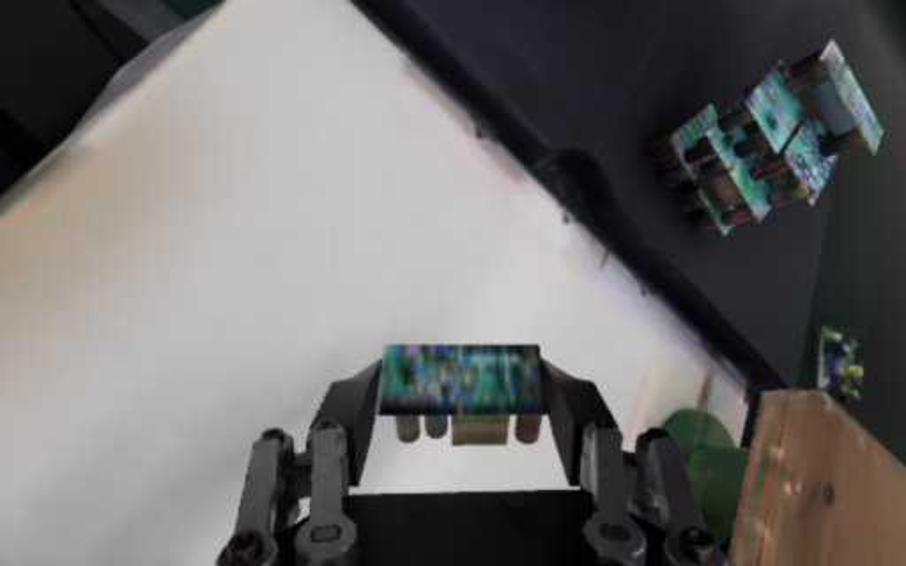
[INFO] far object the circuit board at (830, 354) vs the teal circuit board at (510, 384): the circuit board
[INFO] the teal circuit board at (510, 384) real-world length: 2.4 in
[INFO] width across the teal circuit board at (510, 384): 1.5 in
